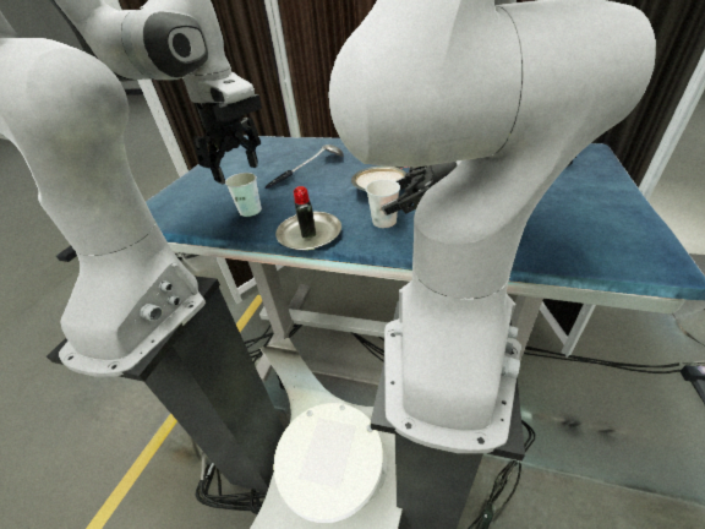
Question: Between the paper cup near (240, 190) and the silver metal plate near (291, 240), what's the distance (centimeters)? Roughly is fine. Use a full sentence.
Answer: The distance of the paper cup near (240, 190) from the silver metal plate near (291, 240) is about 17 centimetres.

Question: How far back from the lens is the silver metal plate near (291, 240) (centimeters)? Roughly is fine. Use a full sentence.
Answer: The range from the camera to the silver metal plate near (291, 240) is 74 centimetres.

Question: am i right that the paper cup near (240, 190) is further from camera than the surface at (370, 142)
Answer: Yes

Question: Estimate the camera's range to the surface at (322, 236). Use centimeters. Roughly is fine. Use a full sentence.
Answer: The range from the camera to the surface at (322, 236) is 74 centimetres.

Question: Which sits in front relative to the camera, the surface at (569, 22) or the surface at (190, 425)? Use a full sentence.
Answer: For the surface at (569, 22) versus the surface at (190, 425), closer to the camera is the surface at (569, 22).

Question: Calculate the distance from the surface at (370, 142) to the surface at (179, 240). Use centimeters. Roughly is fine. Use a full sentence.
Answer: A string stretched from the surface at (370, 142) to the surface at (179, 240) would measure 68 centimetres.

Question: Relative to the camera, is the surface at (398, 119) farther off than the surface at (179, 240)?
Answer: No

